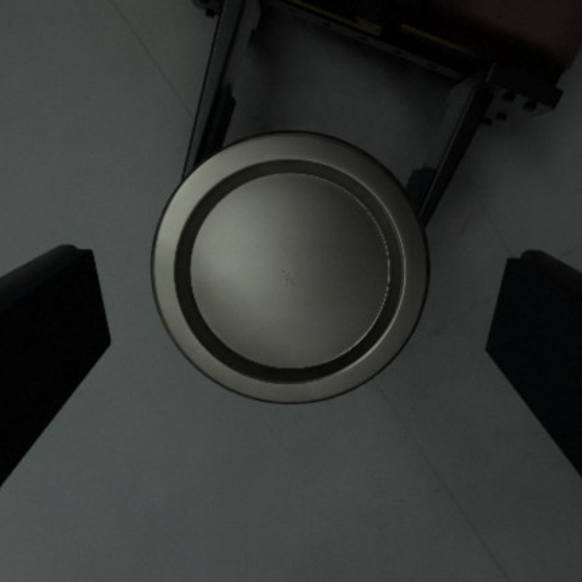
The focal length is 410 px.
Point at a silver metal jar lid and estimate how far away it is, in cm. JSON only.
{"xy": [313, 228], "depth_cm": 10.2}
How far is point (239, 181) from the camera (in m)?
0.099
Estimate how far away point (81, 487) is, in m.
0.248
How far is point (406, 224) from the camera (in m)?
0.098
